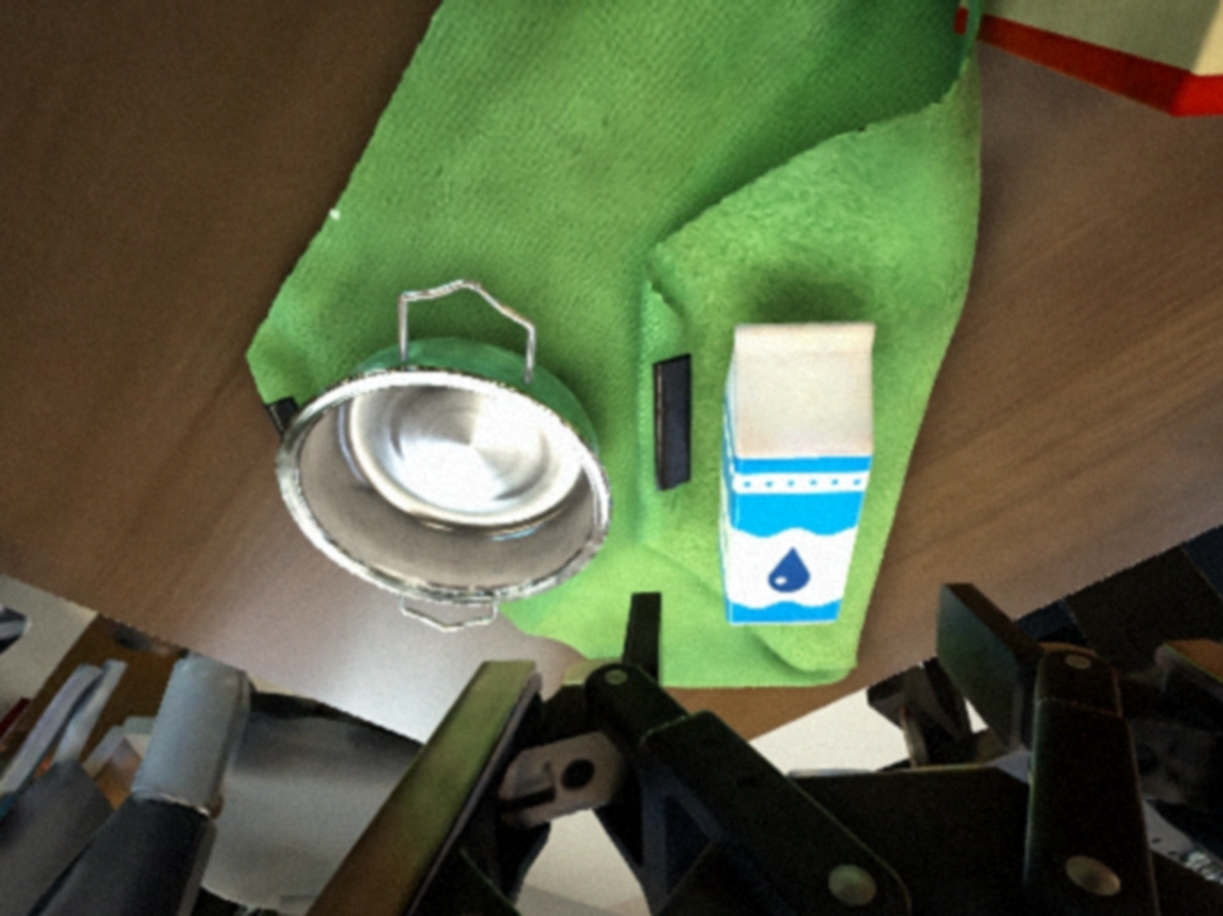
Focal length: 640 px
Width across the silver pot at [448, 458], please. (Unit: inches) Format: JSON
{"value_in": 3.8}
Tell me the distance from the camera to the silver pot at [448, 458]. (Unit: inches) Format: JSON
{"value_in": 9.0}
